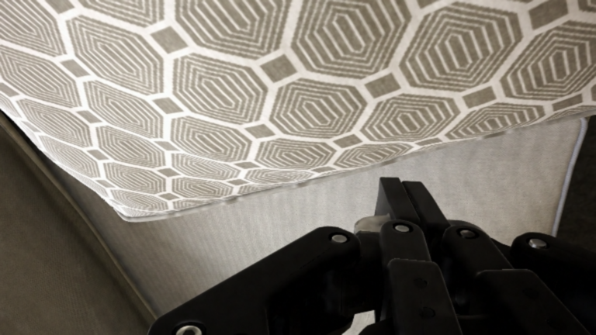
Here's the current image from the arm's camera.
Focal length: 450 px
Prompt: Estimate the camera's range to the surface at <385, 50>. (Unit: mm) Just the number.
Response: 181

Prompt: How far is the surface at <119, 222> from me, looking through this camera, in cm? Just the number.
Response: 66.9

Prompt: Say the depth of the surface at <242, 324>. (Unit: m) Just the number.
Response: 0.084

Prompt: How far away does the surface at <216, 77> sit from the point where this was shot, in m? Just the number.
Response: 0.195

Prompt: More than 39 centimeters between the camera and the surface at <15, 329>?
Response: Yes.

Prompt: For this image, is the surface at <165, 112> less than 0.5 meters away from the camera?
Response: Yes.

